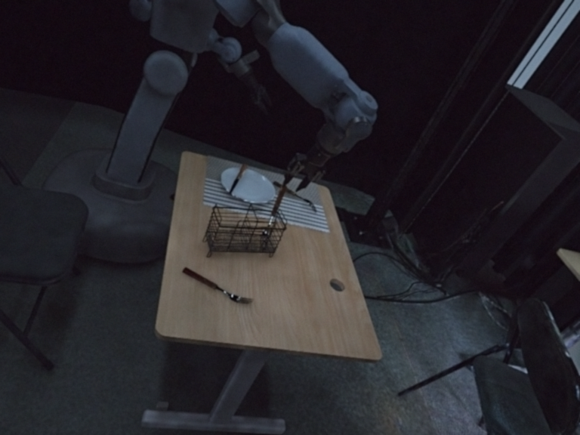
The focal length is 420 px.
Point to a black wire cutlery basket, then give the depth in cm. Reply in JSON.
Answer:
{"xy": [279, 229], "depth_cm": 117.4}

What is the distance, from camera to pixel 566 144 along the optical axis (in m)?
2.06

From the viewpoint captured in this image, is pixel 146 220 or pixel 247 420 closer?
pixel 247 420

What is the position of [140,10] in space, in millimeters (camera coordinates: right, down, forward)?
(-567, -788, 1583)

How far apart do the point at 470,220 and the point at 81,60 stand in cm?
222.4

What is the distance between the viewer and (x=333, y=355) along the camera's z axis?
3.507ft

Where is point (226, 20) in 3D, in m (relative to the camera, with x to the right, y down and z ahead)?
(-0.314, -0.971, 2.047)

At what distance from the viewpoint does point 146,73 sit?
1.38 metres

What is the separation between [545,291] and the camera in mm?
2329

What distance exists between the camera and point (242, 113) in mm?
2339

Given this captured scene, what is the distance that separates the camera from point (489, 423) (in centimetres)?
129.6

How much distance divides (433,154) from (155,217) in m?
1.55

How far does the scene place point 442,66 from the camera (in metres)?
2.21

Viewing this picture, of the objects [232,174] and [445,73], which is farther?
[445,73]

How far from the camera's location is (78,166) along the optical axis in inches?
69.67

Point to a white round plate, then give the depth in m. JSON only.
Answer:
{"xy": [255, 186], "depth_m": 1.517}

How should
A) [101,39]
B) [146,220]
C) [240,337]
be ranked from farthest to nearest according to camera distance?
[101,39] > [146,220] > [240,337]

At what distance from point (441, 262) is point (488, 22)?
4.105 ft

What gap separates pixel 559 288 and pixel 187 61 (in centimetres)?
211.4

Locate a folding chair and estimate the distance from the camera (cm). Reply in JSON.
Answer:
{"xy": [35, 246], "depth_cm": 118.3}
